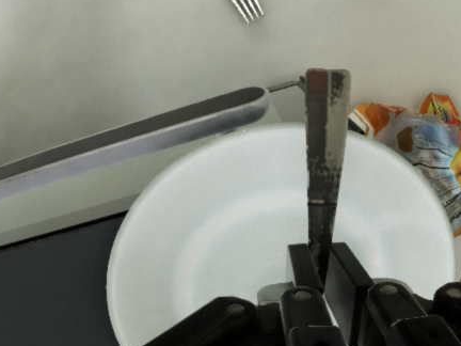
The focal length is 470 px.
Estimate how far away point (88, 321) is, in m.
0.240
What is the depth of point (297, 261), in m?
0.149
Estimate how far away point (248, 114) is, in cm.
21.1
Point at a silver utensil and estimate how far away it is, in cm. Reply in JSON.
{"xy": [321, 127], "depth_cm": 14.9}
